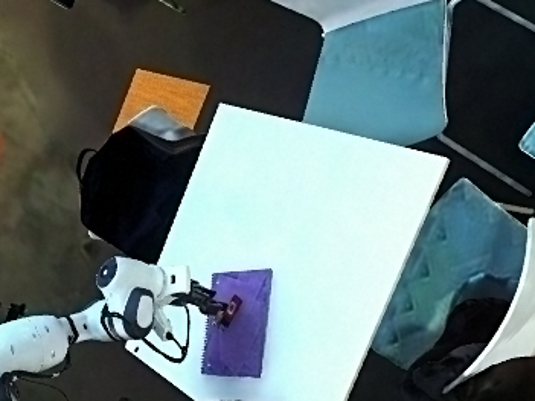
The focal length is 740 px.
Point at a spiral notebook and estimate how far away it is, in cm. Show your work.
Position in the image: (246, 342)
Endpoints: (230, 376), (240, 271)
Apparent size = √((240 - 230)² + (376 - 271)²) = 105 px
Actual size ≈ 26.4 cm
Depth = focal length · actual size / apparent size = 740 · 26.4 / 105 = 186.1 cm
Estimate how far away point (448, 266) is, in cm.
173.8
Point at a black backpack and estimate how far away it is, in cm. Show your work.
Position in the image: (118, 188)
Endpoints: (77, 160), (181, 200)
Apparent size = √((181 - 77)² + (200 - 160)²) = 111 px
Actual size ≈ 31.3 cm
Depth = focal length · actual size / apparent size = 740 · 31.3 / 111 = 208.7 cm
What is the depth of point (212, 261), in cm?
195.8
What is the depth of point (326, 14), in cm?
213.3
